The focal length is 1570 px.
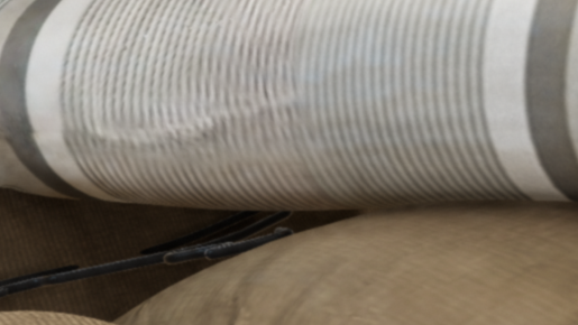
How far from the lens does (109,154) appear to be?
950mm

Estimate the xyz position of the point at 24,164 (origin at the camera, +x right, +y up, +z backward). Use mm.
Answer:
(-170, -1, -1000)

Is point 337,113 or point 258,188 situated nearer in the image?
point 337,113

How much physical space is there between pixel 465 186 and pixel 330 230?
7.5cm

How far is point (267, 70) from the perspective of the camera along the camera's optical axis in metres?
0.880

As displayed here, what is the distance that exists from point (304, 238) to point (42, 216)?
0.322 meters

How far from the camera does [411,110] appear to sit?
0.810m

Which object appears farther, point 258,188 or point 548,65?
point 258,188

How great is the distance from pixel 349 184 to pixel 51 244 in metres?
0.301

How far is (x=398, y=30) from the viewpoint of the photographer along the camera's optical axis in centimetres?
81.4

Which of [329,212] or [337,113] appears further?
[329,212]

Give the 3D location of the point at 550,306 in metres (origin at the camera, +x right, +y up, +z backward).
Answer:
(0.114, -0.063, -0.692)

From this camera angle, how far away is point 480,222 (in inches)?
31.12

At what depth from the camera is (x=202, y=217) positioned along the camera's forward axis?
1.154 metres

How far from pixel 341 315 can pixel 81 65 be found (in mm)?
305

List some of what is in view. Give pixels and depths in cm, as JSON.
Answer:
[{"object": "grey striped pillow", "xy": [168, 111], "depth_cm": 91.9}, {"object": "black bent wire", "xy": [218, 251], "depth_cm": 91.6}]

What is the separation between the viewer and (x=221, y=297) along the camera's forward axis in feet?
2.678

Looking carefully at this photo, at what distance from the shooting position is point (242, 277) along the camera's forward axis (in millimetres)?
821
